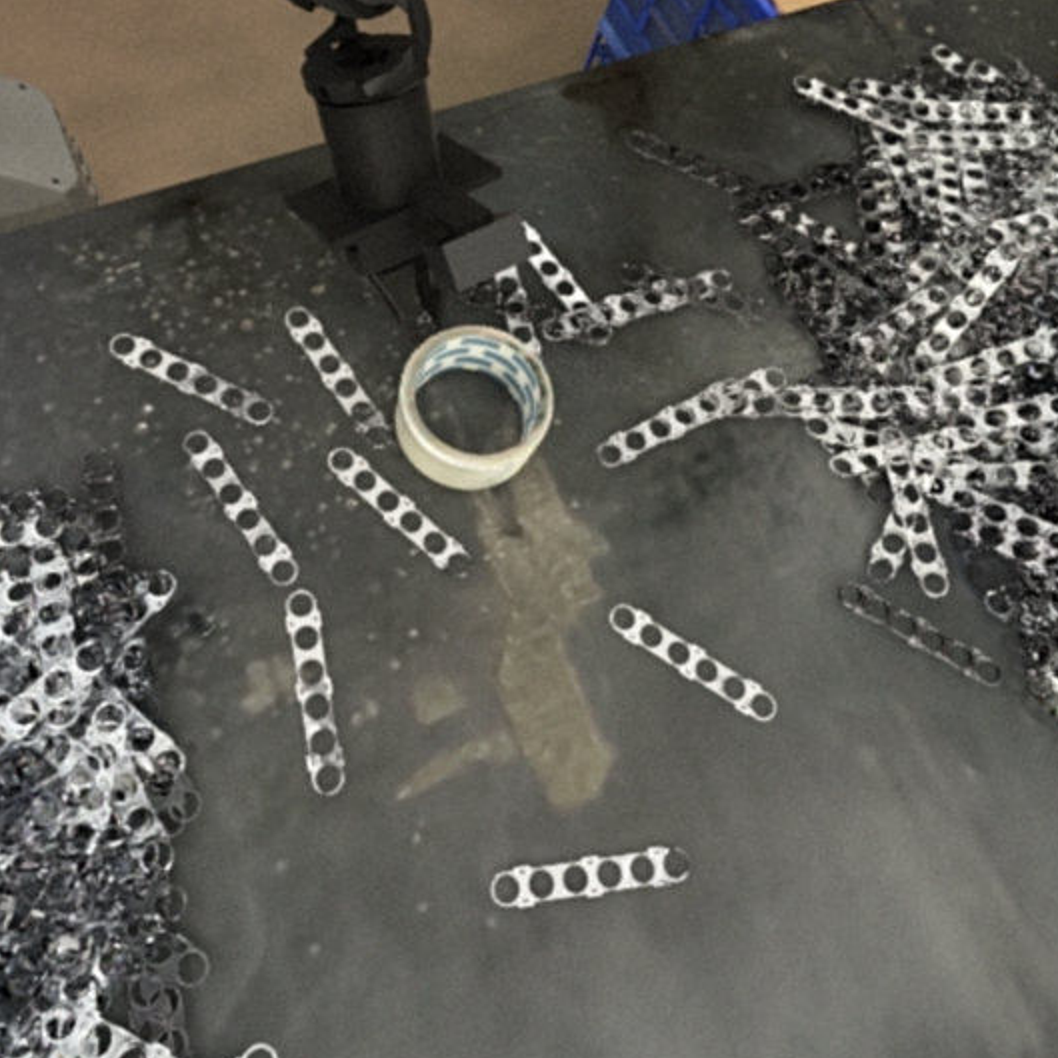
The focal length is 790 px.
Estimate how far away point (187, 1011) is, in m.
0.409
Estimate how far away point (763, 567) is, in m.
0.521
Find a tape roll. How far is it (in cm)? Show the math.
Pixel: (473, 347)
Opposite edges: (421, 471), (519, 340)
Span in the image = sqrt((519 - 421)^2 + (471 - 340)^2) = 164 px
Real span ≈ 10.3 cm
Distance = focal length * real span / span in the image = 790 * 10.3 / 164 = 49.6 cm
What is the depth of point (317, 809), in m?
0.446
